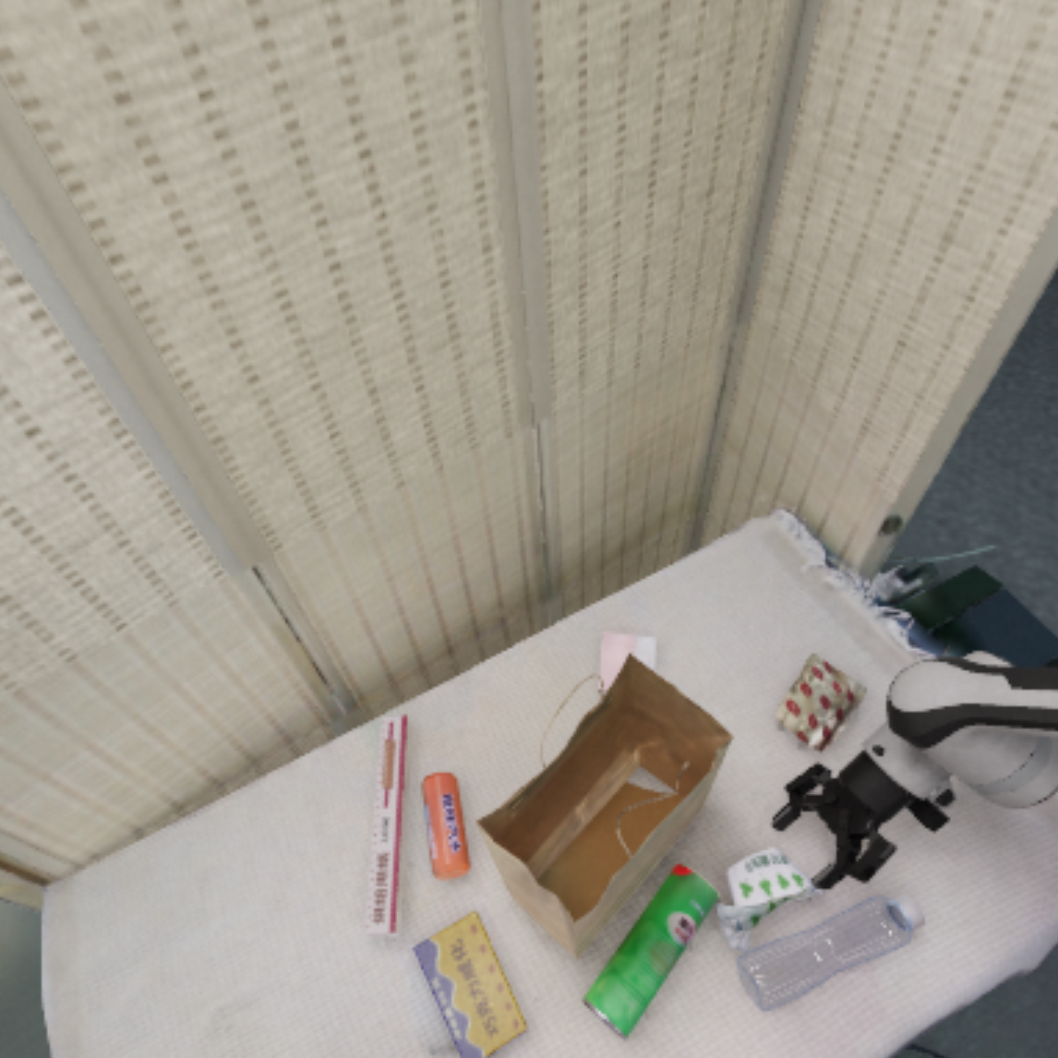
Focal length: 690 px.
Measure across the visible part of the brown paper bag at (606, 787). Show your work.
Physical size ≈ 33.3 cm
Opposite edges: (512, 900), (684, 694)
Size in pixels = √((684 − 512)² + (900 − 694)²) = 268 px
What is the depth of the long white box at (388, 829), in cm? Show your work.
Physical size ≈ 30.7 cm
Opposite edges: (383, 938), (394, 717)
Size in pixels = √((394 − 383)² + (938 − 717)²) = 221 px
Distance = focal length × physical size ÷ size in pixels = 690 × 30.7 ÷ 221 = 95.9 cm
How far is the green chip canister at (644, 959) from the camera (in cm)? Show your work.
Physical size ≈ 20.8 cm
Opposite edges: (602, 1021), (701, 878)
Size in pixels = √((701 − 602)² + (1021 − 878)²) = 174 px
Distance = focal length × physical size ÷ size in pixels = 690 × 20.8 ÷ 174 = 82.5 cm
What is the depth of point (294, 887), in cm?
97.3
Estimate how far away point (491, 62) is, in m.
0.677
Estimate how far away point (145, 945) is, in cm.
94.9
